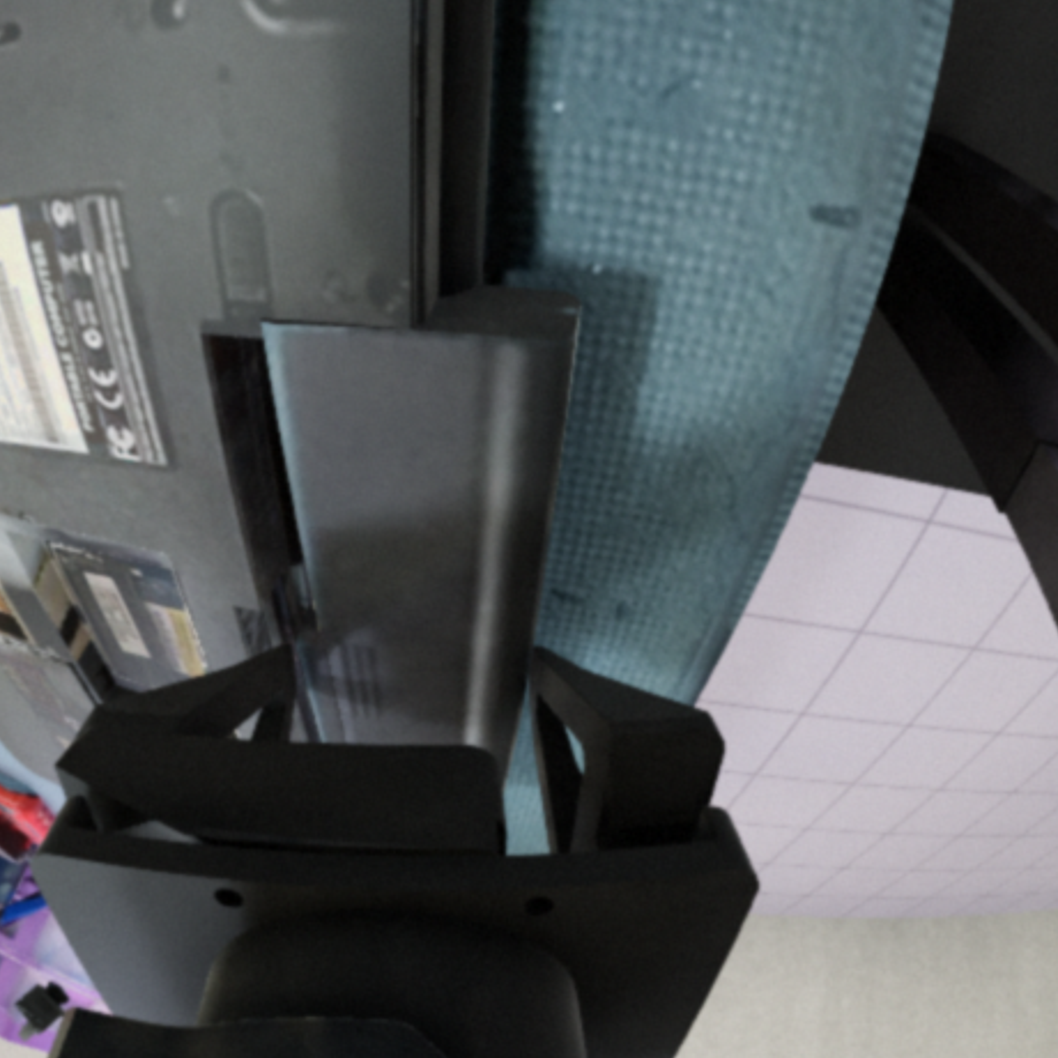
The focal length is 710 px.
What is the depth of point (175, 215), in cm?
10.3
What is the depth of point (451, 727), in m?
0.192
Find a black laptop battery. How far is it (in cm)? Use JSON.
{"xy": [474, 477], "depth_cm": 12.9}
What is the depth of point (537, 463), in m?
0.125
